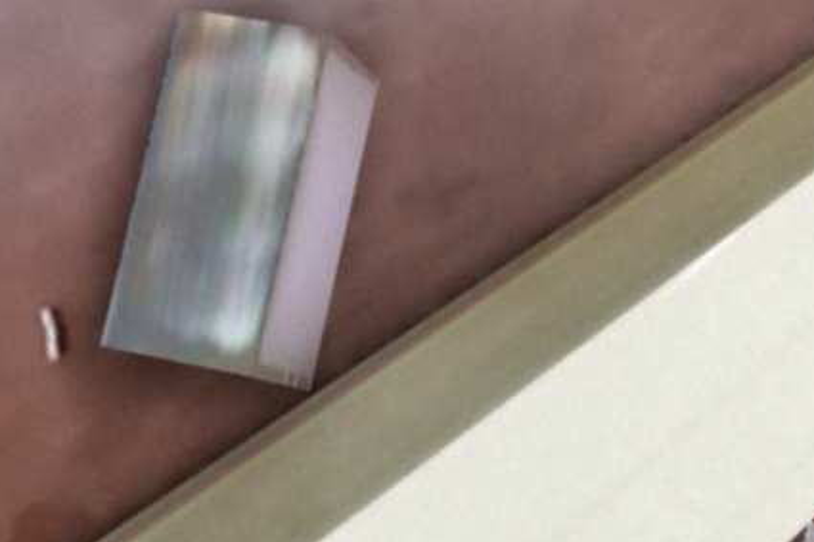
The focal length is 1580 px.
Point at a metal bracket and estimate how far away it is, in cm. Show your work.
Position in the image: (238, 113)
Edge pixels: (205, 367), (281, 23)
Span in pixels = √((281 − 205)² + (367 − 23)²) = 352 px
Real span ≈ 5.6 cm
Distance = focal length × real span ÷ span in pixels = 1580 × 5.6 ÷ 352 = 25.1 cm
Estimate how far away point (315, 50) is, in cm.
25.3
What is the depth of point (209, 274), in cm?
25.1
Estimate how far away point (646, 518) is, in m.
0.28
